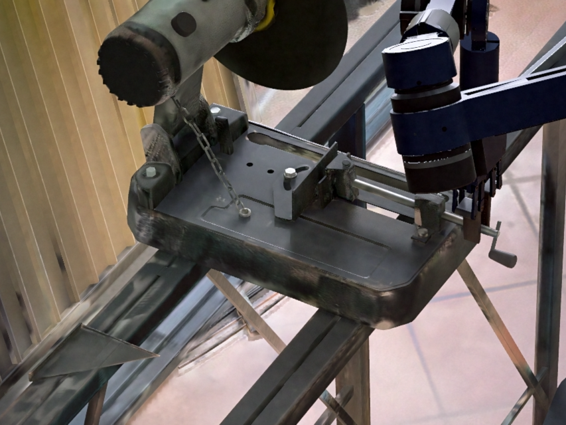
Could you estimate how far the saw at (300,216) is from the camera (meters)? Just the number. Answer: 3.12
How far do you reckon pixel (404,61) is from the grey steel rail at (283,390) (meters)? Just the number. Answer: 0.62
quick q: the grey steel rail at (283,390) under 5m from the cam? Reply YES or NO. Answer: YES
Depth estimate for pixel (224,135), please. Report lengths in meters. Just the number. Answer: 3.21
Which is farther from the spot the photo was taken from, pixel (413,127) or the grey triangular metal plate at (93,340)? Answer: grey triangular metal plate at (93,340)
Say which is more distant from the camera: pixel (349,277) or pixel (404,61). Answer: pixel (349,277)
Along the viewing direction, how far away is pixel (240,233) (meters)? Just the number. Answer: 3.10
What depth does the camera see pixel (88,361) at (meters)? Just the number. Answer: 2.99
